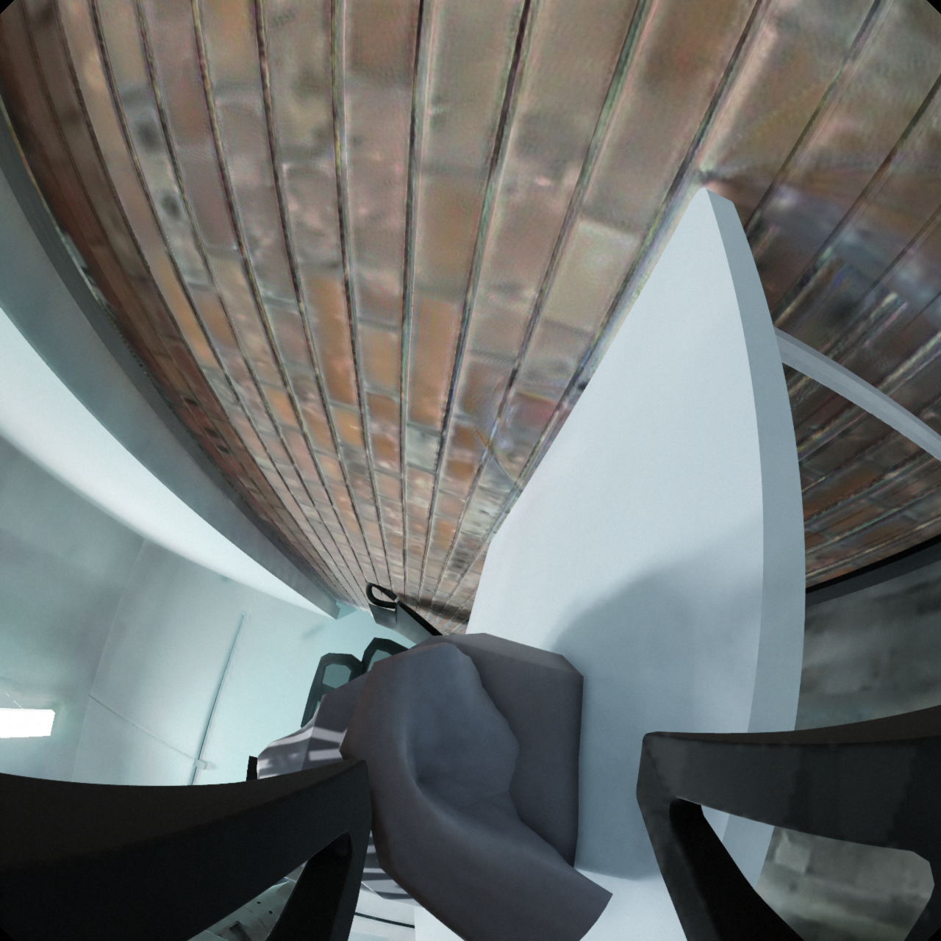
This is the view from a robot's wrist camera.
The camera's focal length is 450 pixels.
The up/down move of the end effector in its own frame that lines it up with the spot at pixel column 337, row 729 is 0.042 m down.
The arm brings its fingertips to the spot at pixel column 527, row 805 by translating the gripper 0.017 m to the right, 0.074 m down and 0.097 m forward.
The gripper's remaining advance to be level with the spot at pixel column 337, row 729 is 0.103 m.
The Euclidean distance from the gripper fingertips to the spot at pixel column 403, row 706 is 0.058 m.
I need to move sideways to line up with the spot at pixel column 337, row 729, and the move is 0.062 m to the left.
